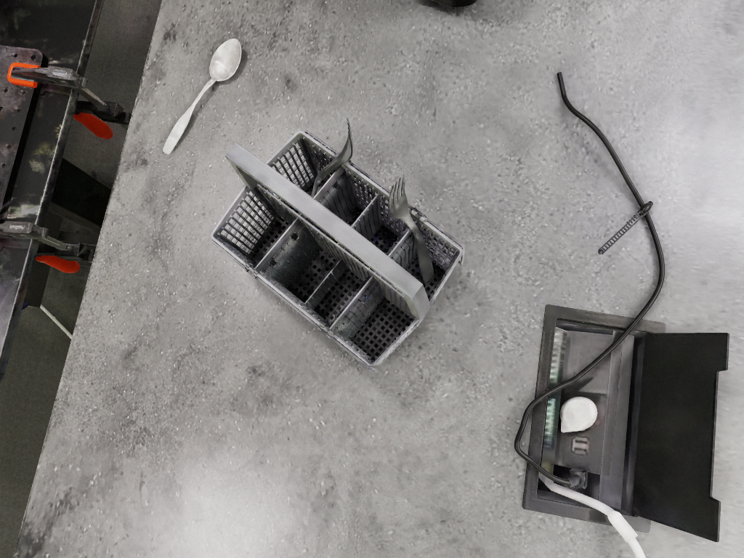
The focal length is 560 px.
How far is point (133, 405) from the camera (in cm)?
66.9
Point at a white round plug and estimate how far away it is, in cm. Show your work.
Location: (577, 410)
Edge pixels: (560, 415), (597, 413)
Apparent span = sqrt((597 - 560)^2 + (415 - 413)^2) = 37 px
Physical span: about 4.0 cm
Depth = focal length * physical span / apparent span = 560 * 4.0 / 37 = 60.5 cm
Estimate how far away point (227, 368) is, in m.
0.669
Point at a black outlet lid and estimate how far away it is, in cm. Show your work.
Location: (681, 464)
Edge pixels: (675, 528), (685, 332)
Apparent span = sqrt((685 - 675)^2 + (528 - 332)^2) = 196 px
Physical span: about 19.9 cm
Depth = focal length * physical span / apparent span = 560 * 19.9 / 196 = 56.9 cm
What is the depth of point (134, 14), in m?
1.877
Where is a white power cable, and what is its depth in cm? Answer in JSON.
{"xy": [616, 521], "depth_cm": 59.1}
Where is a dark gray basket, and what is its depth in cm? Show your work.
Location: (356, 241)
Edge pixels: (225, 156), (425, 314)
Apparent span = sqrt((425 - 225)^2 + (314 - 156)^2) = 255 px
Physical span: about 22.8 cm
Depth = focal length * physical span / apparent span = 560 * 22.8 / 255 = 50.1 cm
